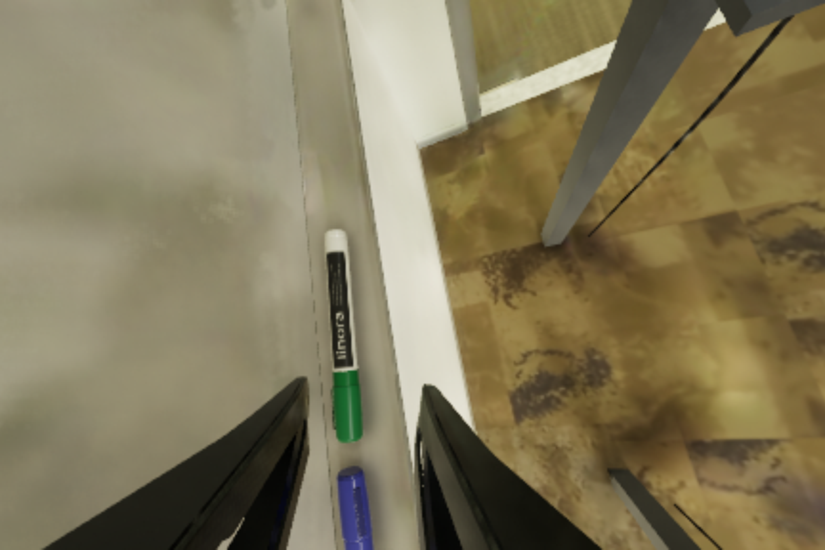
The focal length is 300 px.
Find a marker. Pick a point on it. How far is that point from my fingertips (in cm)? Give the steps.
Where the fingertips would meet: pixel (361, 400), depth ~ 9.3 cm
Marker: pixel (342, 279), depth ~ 19.5 cm
Ahead = object depth - fingertip depth = 19.5 - 9.3 = 10.2 cm
Right of the fingertips ~ -1.6 cm
Down from the fingertips ~ -3.6 cm
Straight-line distance = sqrt(ahead**2 + right**2 + down**2) = sqrt(10.2**2 + (-1.6)**2 + (-3.6)**2) = 10.9 cm
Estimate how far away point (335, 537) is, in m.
0.18
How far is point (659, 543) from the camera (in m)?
0.50
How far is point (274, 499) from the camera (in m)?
0.07
